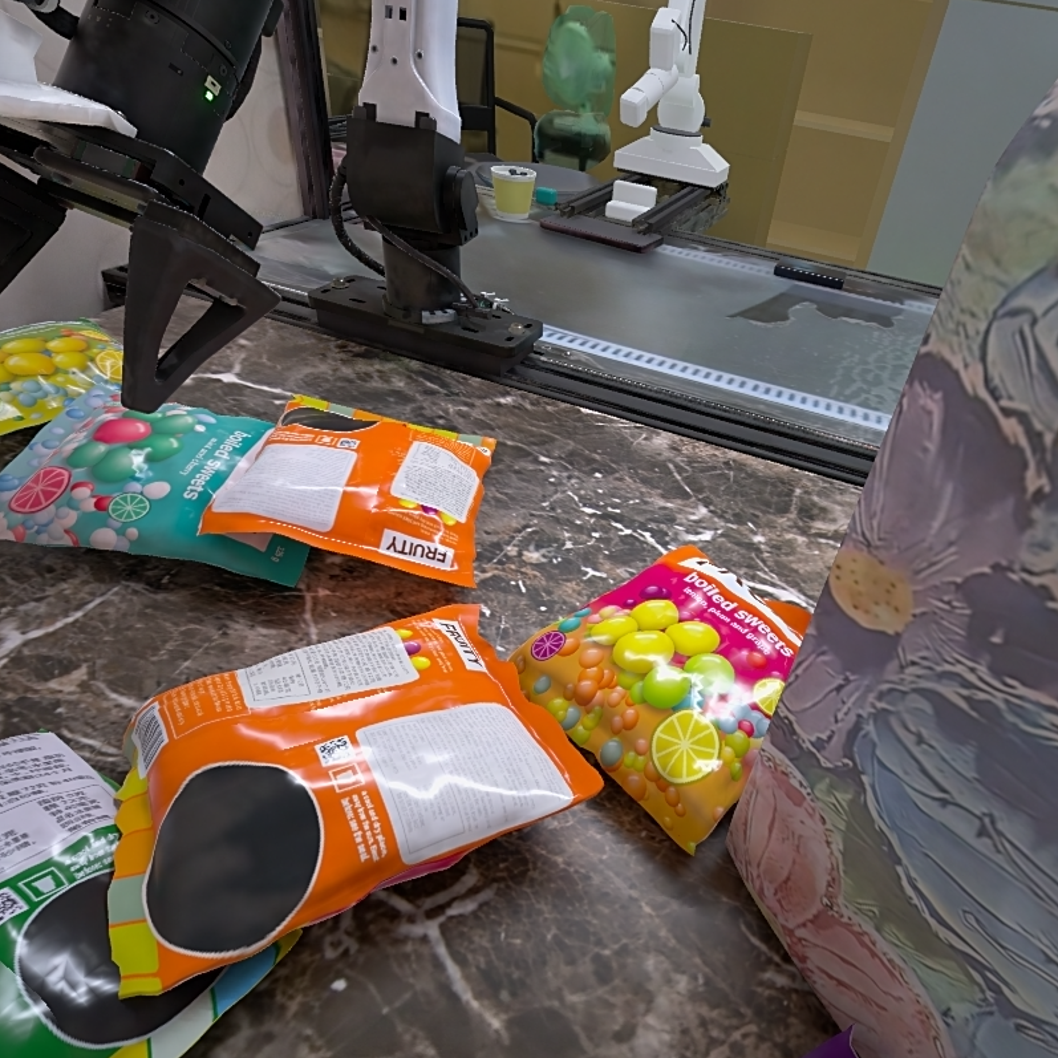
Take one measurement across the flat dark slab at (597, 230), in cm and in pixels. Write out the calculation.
True size ≈ 16.0 cm
Edge pixels: (546, 217), (658, 246)
Apparent size = √((658 − 546)² + (246 − 217)²) = 116 px
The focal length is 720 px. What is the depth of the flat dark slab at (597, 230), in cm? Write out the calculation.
Depth = focal length × true size / apparent size = 720 × 16.0 / 116 = 99.3 cm
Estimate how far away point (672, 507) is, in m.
0.476
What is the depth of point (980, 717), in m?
0.165
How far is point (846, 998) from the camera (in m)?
0.233
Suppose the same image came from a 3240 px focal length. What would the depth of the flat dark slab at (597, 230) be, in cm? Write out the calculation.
Depth = focal length × true size / apparent size = 3240 × 16.0 / 116 = 446.9 cm
